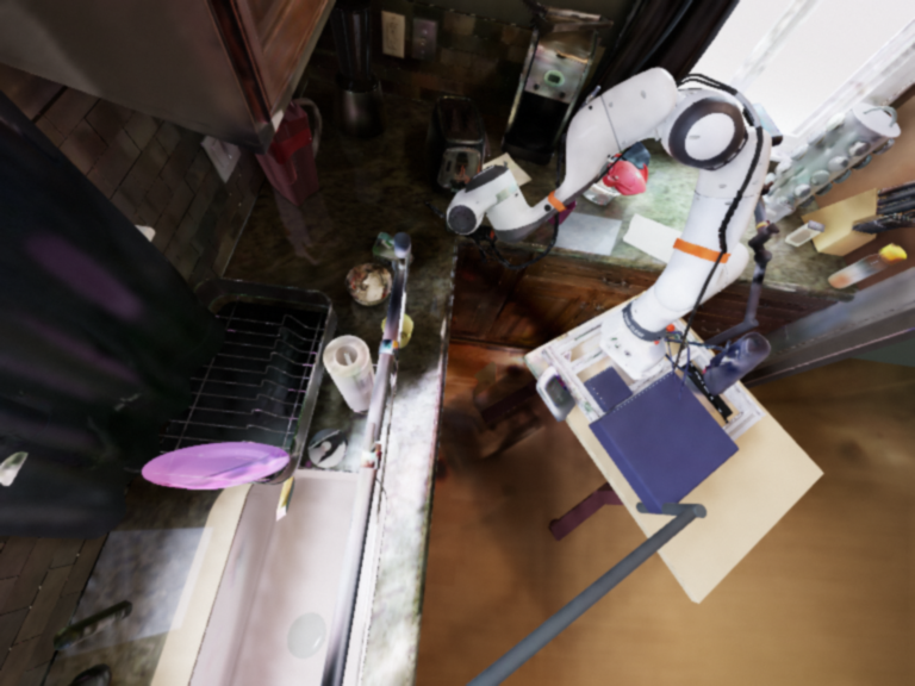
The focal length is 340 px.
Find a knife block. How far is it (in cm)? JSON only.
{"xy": [847, 212], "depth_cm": 124.7}
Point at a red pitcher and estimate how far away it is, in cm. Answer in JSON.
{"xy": [299, 180], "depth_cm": 99.3}
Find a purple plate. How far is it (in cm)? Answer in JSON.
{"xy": [194, 474], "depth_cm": 56.7}
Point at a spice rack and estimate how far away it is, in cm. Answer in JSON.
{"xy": [866, 132], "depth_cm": 110.6}
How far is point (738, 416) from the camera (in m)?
1.09
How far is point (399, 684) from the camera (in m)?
0.64
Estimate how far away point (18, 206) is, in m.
0.39
